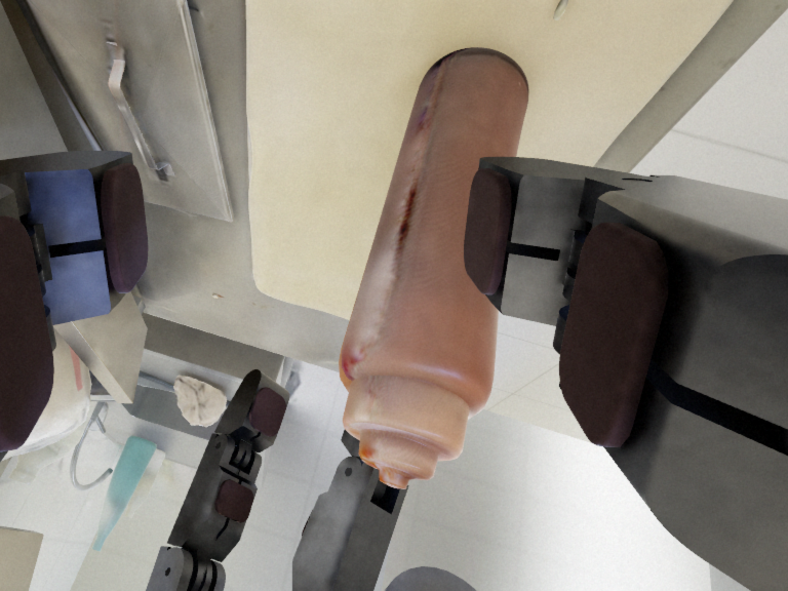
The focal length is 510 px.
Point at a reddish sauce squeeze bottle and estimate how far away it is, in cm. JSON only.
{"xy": [446, 322], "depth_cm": 20.7}
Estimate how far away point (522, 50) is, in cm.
29.6
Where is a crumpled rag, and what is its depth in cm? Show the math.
Pixel: (197, 395)
Edges: (175, 392), (220, 415)
Span in pixels = √((220 − 175)² + (415 − 392)²) = 51 px
Physical span ≈ 11.0 cm
Depth = focal length × physical span / span in pixels = 510 × 11.0 / 51 = 110.0 cm
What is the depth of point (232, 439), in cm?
35.7
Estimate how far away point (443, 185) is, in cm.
24.6
